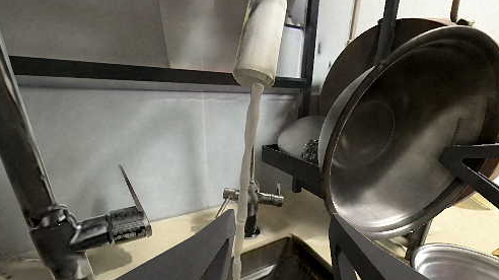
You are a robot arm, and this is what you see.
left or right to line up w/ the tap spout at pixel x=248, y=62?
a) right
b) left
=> b
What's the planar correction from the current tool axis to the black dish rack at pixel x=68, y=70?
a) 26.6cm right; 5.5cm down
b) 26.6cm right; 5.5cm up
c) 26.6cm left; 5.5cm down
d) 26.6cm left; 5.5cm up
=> d
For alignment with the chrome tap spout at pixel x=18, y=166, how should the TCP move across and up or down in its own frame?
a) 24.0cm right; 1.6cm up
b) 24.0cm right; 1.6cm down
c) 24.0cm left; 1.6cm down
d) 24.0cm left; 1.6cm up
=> c
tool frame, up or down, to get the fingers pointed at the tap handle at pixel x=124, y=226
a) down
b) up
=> a
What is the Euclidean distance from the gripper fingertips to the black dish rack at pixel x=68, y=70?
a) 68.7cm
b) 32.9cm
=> b
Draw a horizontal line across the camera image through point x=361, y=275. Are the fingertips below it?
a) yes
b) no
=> b
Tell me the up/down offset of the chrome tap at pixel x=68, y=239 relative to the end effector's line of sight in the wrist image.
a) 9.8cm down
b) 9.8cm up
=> a
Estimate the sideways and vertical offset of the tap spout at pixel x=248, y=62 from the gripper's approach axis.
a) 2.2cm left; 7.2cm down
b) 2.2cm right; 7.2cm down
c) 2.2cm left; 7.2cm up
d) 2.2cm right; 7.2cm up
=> c
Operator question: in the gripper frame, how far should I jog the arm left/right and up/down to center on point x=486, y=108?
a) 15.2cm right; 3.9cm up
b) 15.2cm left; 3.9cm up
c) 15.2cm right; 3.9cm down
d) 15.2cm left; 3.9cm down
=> a
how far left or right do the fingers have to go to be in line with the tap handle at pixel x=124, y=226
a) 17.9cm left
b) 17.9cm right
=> a
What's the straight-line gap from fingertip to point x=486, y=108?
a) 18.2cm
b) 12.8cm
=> a
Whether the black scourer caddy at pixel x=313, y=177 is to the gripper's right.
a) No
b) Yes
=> b
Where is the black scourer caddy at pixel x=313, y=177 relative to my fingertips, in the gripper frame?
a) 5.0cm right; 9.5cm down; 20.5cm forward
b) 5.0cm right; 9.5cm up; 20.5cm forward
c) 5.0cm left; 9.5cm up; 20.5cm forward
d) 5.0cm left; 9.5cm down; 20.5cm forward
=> a
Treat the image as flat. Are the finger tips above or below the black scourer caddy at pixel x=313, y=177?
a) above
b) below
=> b
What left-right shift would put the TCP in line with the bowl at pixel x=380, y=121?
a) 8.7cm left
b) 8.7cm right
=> b
